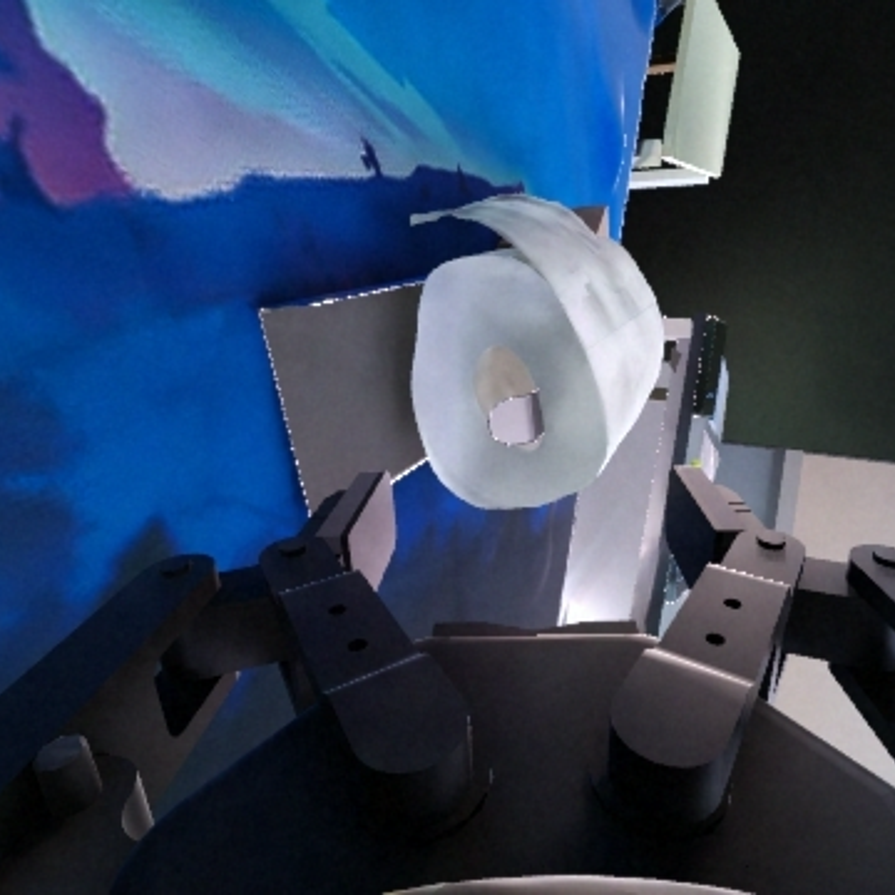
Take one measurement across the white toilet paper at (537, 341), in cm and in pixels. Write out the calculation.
Real size ≈ 15.1 cm
Endpoints: (535, 196), (540, 504)
Size in pixels = √((540 − 535)² + (504 − 196)²) = 308 px
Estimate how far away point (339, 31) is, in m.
0.228
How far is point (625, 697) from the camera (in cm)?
6.3
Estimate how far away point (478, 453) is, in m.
0.266
